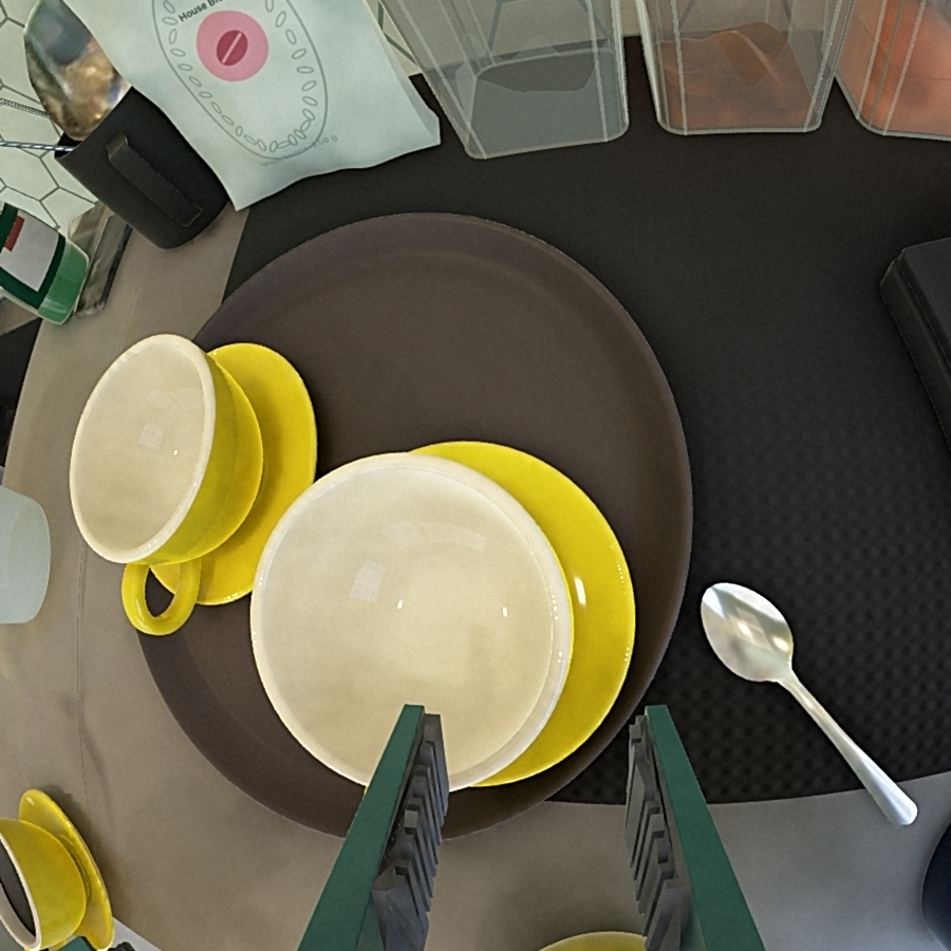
Looking at the image, is the yellow cup seen at (x=406, y=549) situated on the gripper's left or right? Answer: Left.
gripper pushed 91 mm where it points... still short of the white coffee bag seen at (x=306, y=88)? Return a boolean. Answer: True
from the fingertips, is the spot at pixel (x=558, y=779) under 110 mm away
Return a boolean. Answer: True
How far must I push the gripper forward so the fingertips line up with the yellow cup seen at (x=406, y=549)? Answer: 92 mm.
Move the jaws to point at the white coffee bag: how far each way? Answer: Left: 121 mm, then up: 215 mm.
How much should the hand move up or down, in its own frame, to line up with the yellow cup seen at (x=406, y=549)? Answer: Up: 6 mm.
Where does the spot at pixel (x=79, y=175) sit, left or right, with respect to the gripper? Answer: Left.
